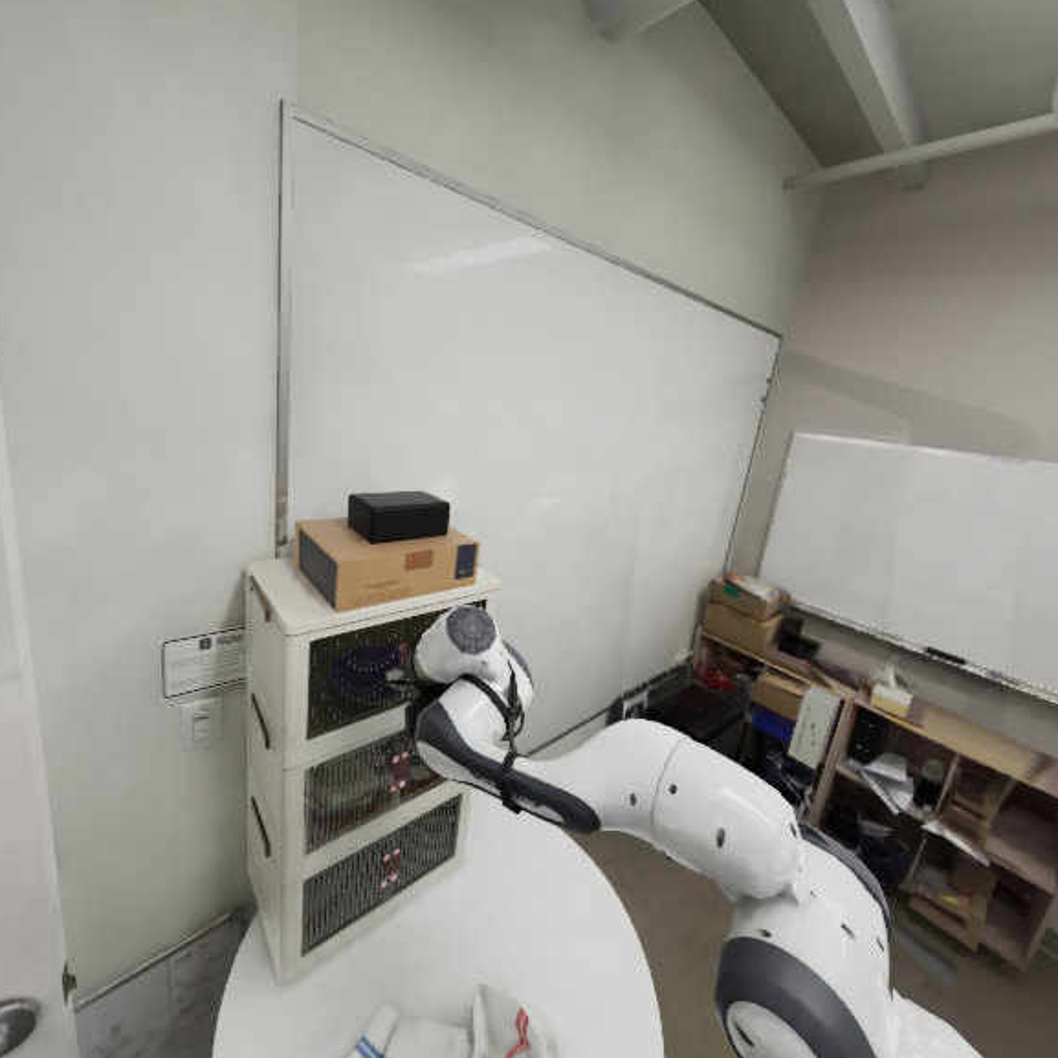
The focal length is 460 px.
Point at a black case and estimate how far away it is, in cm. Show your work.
Position in the image: (407, 512)
Endpoints: (347, 517), (449, 517)
Apparent size = 449 - 347 = 102 px
Real size: about 21.0 cm
Depth = focal length * real size / apparent size = 460 * 21.0 / 102 = 94.7 cm
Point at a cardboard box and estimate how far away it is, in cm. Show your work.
Position in the image: (450, 562)
Endpoints: (293, 562), (476, 571)
Apparent size = sqrt((476 - 293)^2 + (571 - 562)^2) = 183 px
Real size: about 38.4 cm
Depth = focal length * real size / apparent size = 460 * 38.4 / 183 = 96.5 cm
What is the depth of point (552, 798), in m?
0.482
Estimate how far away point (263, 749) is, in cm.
95.5
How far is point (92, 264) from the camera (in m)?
0.735
